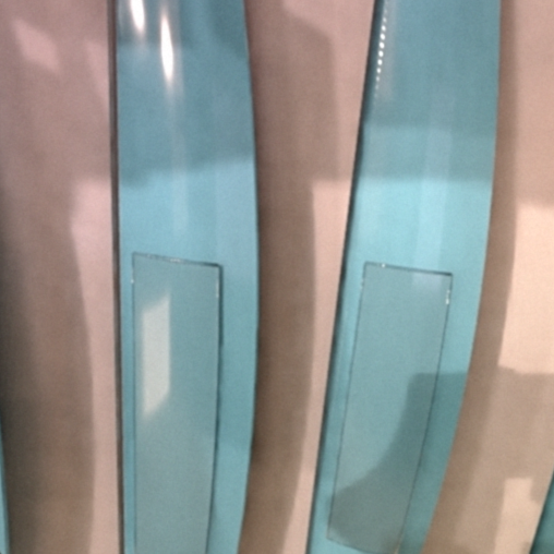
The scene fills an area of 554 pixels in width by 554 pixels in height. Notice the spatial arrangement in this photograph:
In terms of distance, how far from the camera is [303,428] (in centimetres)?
18.7

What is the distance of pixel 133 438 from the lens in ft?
0.56

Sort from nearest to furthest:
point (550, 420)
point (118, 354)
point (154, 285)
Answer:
1. point (154, 285)
2. point (118, 354)
3. point (550, 420)

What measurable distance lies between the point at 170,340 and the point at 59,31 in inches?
3.82

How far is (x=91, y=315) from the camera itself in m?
0.16

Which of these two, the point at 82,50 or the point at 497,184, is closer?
the point at 82,50

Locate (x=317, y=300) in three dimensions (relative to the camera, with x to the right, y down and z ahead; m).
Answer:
(0.015, 0.009, 0.173)

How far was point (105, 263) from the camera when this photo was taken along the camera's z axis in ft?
0.51

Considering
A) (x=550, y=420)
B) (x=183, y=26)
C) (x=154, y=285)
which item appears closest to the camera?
(x=183, y=26)

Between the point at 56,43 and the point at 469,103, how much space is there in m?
0.13

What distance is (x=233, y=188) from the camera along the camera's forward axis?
140 mm

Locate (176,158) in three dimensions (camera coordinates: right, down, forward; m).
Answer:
(-0.030, -0.035, 0.139)

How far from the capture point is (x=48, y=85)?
0.459 feet

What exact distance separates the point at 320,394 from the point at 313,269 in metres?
0.05

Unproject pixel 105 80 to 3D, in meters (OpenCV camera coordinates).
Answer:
(-0.051, -0.059, 0.141)

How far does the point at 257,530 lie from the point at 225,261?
0.418 ft

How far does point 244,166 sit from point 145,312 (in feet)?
0.19

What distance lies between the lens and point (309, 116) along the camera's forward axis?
0.15 m

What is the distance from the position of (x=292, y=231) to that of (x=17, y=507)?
0.15 m

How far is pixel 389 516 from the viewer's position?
18.6cm

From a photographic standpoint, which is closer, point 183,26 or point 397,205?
point 183,26

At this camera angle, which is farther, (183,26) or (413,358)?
(413,358)

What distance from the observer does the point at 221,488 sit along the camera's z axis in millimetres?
167
